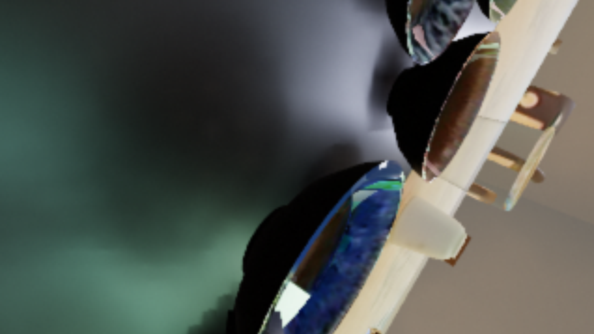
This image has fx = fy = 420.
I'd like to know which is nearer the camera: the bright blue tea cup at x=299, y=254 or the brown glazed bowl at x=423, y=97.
the bright blue tea cup
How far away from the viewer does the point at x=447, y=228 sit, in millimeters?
381 millimeters
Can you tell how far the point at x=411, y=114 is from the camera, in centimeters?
22.3 centimeters
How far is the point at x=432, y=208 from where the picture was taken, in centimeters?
39.6 centimeters
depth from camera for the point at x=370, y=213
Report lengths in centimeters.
15.9 centimeters
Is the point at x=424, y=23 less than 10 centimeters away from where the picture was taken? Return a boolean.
false
